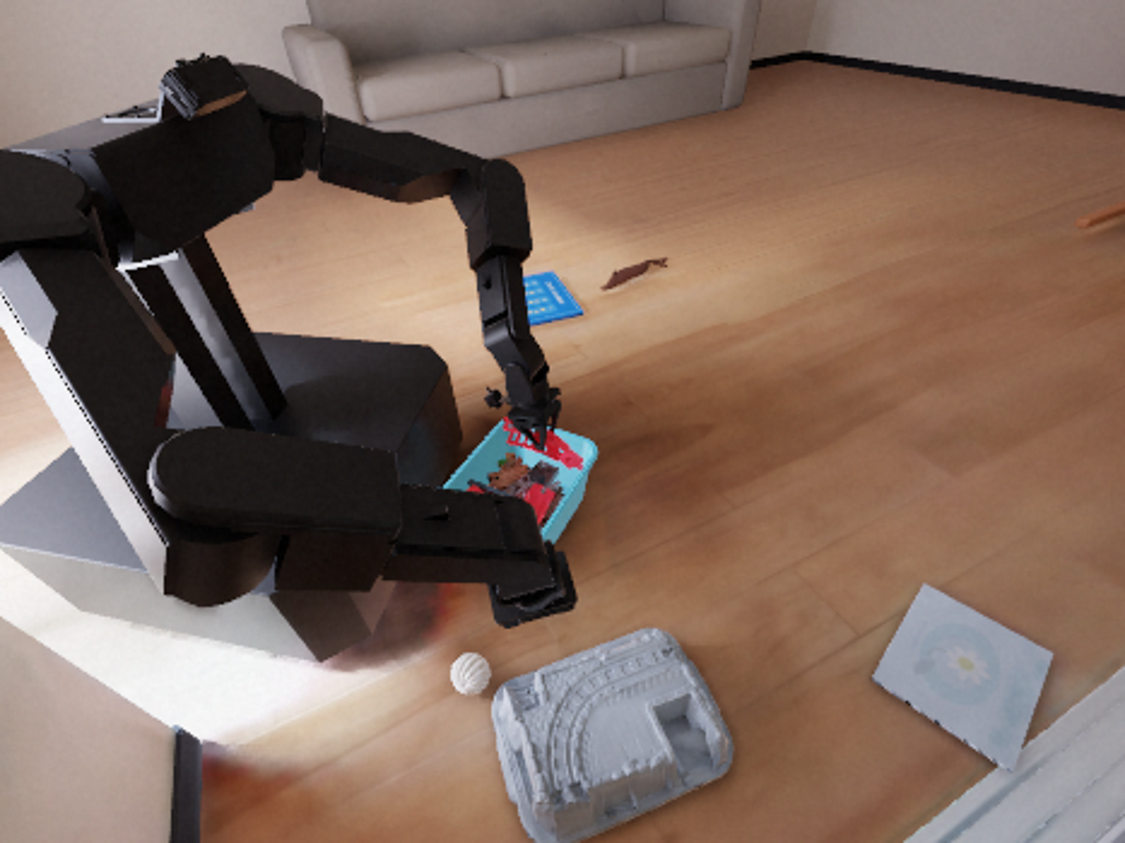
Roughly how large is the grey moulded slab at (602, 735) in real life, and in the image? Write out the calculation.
Physical span ≈ 31.2 cm
Edges: (505, 777), (708, 690)
Span in pixels = √((708 − 505)² + (777 − 690)²) = 221 px
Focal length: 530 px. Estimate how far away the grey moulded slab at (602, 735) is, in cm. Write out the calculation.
Depth = focal length × physical span / span in pixels = 530 × 31.2 / 221 = 74.8 cm
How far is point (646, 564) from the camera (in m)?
1.000
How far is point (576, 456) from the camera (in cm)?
103.7
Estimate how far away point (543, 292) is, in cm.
175.6
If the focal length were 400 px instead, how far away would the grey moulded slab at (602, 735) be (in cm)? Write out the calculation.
Depth = focal length × physical span / span in pixels = 400 × 31.2 / 221 = 56.5 cm
